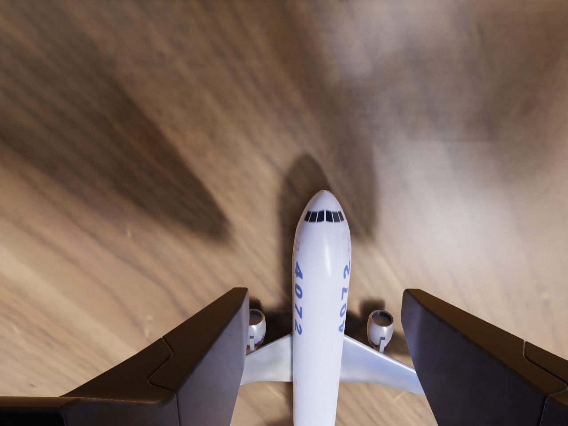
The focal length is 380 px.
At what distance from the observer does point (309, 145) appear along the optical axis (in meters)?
0.10

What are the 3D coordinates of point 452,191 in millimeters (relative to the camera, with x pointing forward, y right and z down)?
(112, 50, -6)

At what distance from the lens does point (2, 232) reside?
12.4cm

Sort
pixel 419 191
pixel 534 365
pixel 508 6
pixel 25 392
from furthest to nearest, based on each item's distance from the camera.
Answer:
pixel 25 392 → pixel 419 191 → pixel 508 6 → pixel 534 365

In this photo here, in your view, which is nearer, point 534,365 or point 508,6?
point 534,365

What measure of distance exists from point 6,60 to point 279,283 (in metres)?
0.10

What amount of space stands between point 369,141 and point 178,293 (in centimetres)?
8.5

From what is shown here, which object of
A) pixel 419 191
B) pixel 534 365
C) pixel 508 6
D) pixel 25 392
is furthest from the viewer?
pixel 25 392

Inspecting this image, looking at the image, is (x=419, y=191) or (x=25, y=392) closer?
(x=419, y=191)

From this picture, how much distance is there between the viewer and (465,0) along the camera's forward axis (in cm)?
8.6

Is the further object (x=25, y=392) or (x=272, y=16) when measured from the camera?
(x=25, y=392)

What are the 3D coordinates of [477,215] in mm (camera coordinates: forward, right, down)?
(116, 60, 1)

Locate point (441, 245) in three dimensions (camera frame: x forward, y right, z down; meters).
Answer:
(0.122, 0.051, 0.011)

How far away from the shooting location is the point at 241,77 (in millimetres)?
96

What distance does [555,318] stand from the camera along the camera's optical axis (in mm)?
138

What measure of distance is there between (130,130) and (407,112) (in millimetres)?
76

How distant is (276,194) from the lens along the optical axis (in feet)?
0.37

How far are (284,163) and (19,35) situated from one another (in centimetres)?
7.3

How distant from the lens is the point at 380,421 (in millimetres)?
176

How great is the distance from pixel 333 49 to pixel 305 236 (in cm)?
4.7

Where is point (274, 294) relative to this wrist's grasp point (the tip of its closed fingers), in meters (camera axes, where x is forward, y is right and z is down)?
(0.029, -0.015, 0.003)

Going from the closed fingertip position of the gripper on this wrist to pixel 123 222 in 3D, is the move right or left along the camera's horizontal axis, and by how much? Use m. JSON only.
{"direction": "left", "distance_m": 0.063}

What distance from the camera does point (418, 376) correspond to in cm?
9.2

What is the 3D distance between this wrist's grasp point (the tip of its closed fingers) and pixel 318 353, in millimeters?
19

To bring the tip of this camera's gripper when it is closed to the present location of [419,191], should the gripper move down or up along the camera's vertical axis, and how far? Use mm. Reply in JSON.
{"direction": "up", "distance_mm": 33}

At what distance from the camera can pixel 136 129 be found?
4.09 inches

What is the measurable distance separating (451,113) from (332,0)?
0.139 feet
